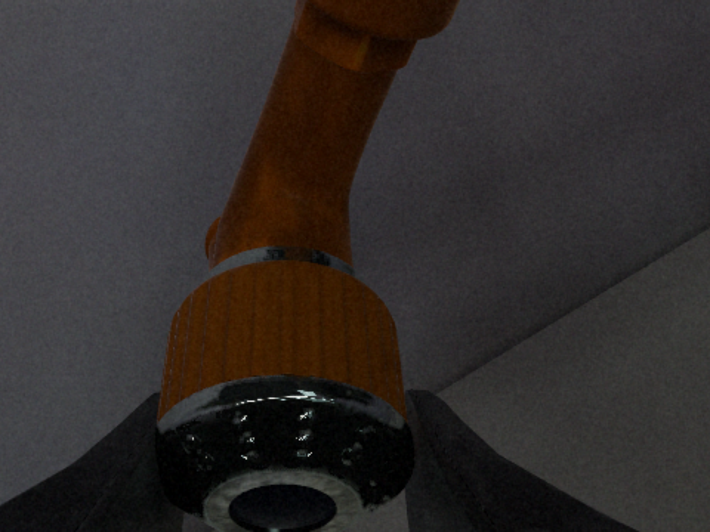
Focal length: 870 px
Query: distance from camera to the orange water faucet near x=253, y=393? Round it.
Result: 11 centimeters.
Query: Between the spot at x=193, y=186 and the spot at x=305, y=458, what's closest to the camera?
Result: The spot at x=305, y=458.
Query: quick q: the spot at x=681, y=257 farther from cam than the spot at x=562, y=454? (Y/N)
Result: Y.
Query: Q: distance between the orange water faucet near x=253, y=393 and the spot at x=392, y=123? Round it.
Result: 41 centimeters.
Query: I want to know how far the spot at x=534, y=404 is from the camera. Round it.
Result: 52 centimeters.
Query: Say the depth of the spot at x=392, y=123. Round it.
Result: 51 centimeters.
